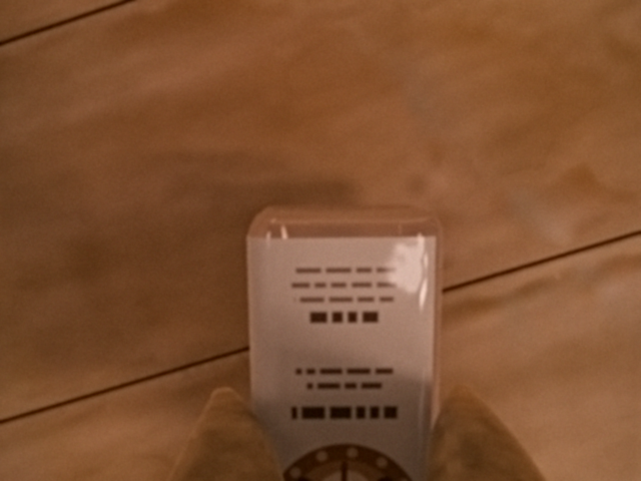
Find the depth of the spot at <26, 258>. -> 8.7 inches
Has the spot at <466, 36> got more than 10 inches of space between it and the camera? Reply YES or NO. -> NO
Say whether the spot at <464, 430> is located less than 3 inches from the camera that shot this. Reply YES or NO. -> NO
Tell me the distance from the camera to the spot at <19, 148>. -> 8.4 inches
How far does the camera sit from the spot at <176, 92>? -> 8.3 inches
